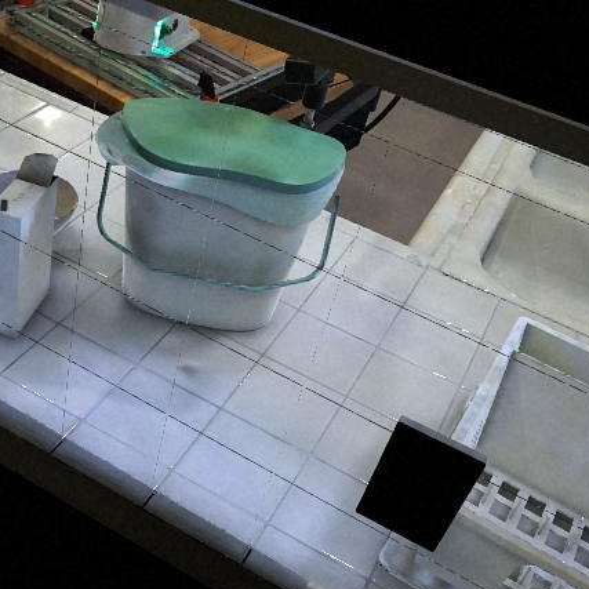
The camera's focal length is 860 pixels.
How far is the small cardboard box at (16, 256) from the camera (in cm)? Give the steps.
Physical size: about 20.7 cm
Endpoints: (10, 336), (26, 155)
Size in the image = sqrt((26 - 10)^2 + (336 - 155)^2) = 182 px
Distance = focal length * physical size / size in the image = 860 * 20.7 / 182 = 97.8 cm
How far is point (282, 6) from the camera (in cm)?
53.2
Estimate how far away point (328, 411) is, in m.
0.999
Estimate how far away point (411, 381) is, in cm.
106.3
